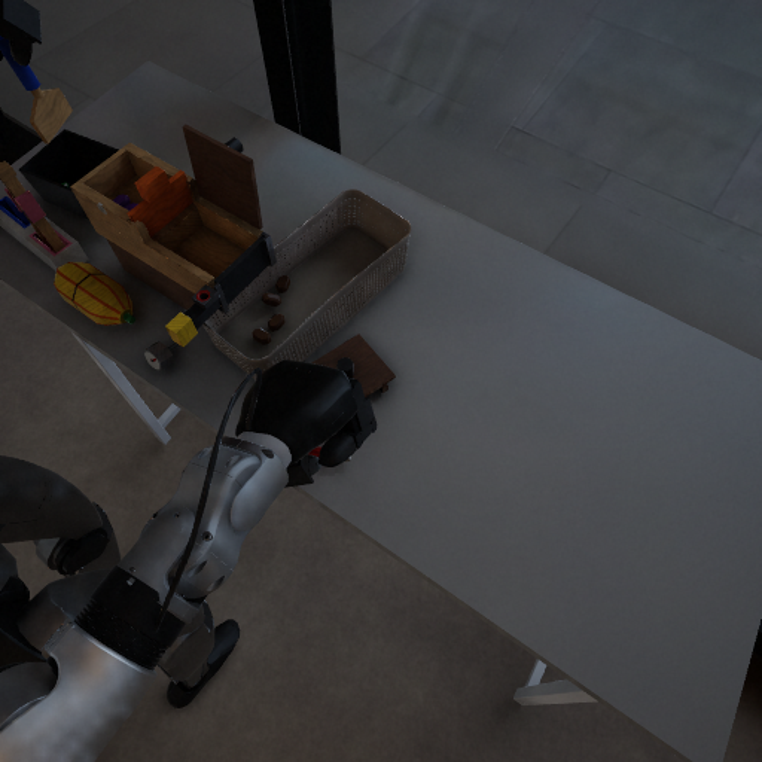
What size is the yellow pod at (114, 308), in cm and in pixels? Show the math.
True size ≈ 6.9 cm
Edge pixels: (80, 283), (133, 322)
Size in the image = √((133 − 80)² + (322 − 283)²) = 66 px
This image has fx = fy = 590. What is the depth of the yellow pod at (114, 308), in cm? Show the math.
Distance from the camera = focal length × true size / size in the image = 590 × 6.9 / 66 = 61.7 cm
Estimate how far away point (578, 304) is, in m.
0.680
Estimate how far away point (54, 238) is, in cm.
66.9
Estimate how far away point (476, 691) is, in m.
1.148
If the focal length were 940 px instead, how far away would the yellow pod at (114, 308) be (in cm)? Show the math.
Distance from the camera = focal length × true size / size in the image = 940 × 6.9 / 66 = 98.3 cm
